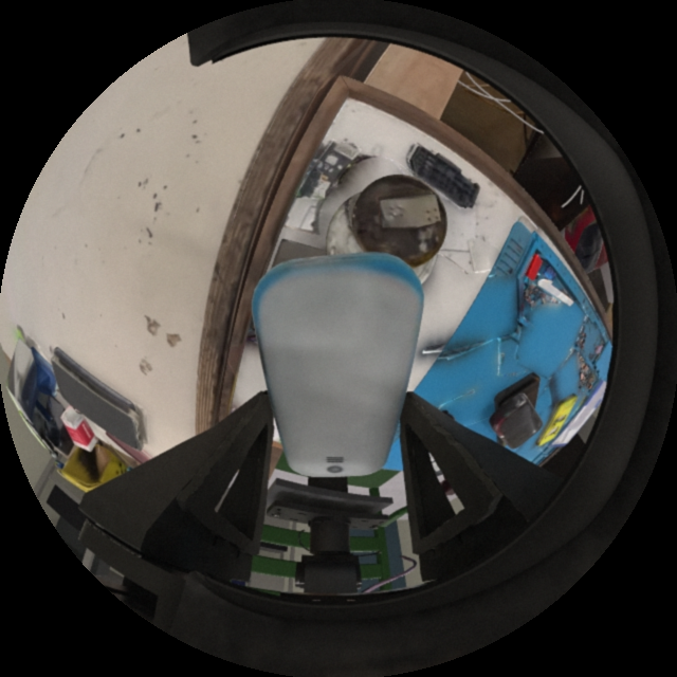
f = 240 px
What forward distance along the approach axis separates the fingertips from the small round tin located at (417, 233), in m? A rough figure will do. The fingertips would come level with the small round tin located at (417, 233) after a forward move of 0.07 meters.
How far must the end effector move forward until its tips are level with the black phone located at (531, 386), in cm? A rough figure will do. Looking down the gripper's axis, the fingertips are behind the black phone located at (531, 386) by 8 centimeters.
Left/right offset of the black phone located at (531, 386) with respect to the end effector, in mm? The side offset from the fingertips to the black phone located at (531, 386) works out to 230 millimeters to the right.
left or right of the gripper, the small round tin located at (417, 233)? Relative to the gripper, the small round tin located at (417, 233) is on the right.
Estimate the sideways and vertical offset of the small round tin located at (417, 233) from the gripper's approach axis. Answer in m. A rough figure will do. The alignment correction needed for the small round tin located at (417, 233) in gripper coordinates is 0.05 meters to the right and 0.07 meters up.
